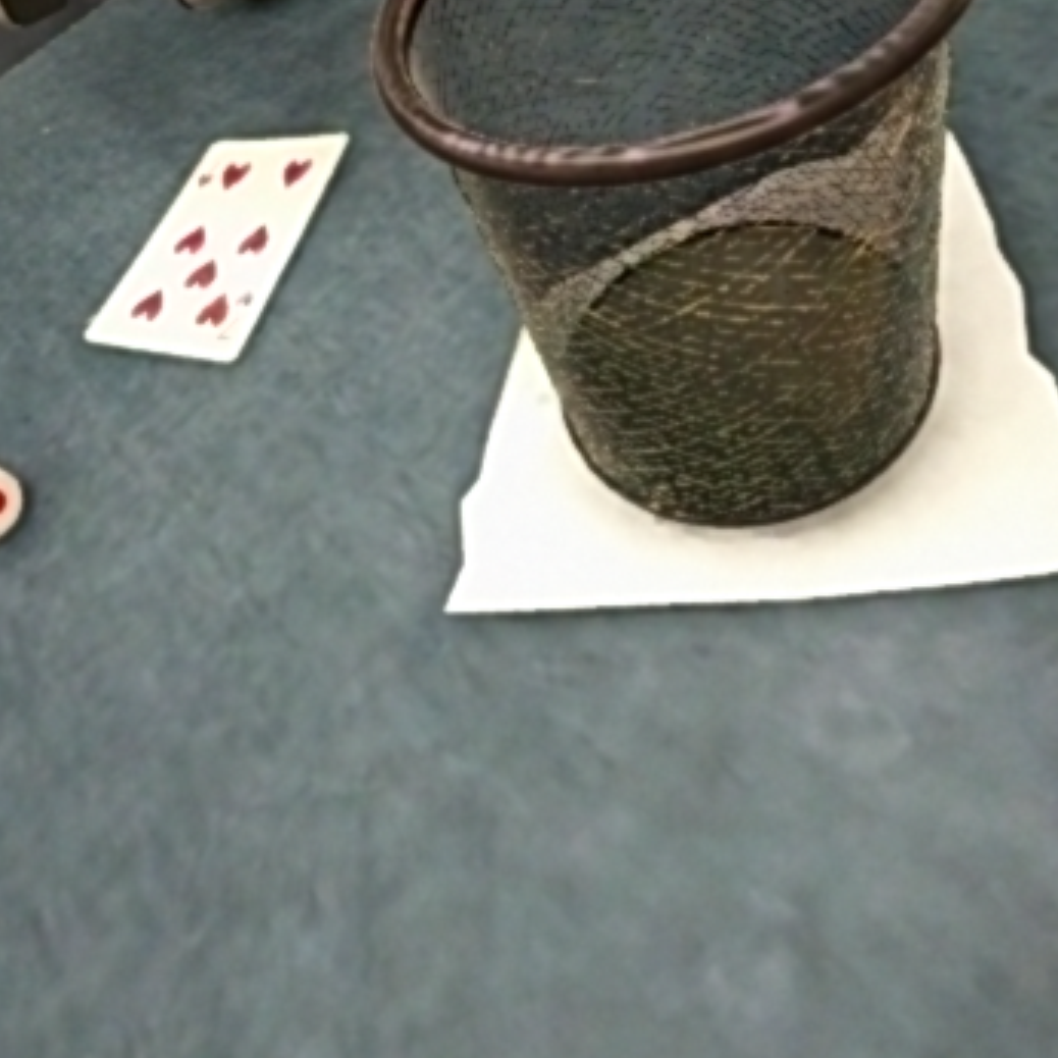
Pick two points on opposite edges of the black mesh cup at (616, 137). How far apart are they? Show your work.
True size ≈ 8.1 cm
Edge pixels: (382, 106), (941, 181)
Size in the image = √((941 - 382)² + (181 - 106)²) = 564 px
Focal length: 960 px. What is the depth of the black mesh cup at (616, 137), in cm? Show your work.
Distance from the camera = focal length × true size / size in the image = 960 × 8.1 / 564 = 13.8 cm
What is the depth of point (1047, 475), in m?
0.185
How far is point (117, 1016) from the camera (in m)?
0.177
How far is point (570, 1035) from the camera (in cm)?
15.7
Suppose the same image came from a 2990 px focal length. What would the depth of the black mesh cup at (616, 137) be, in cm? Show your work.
Distance from the camera = focal length × true size / size in the image = 2990 × 8.1 / 564 = 42.9 cm
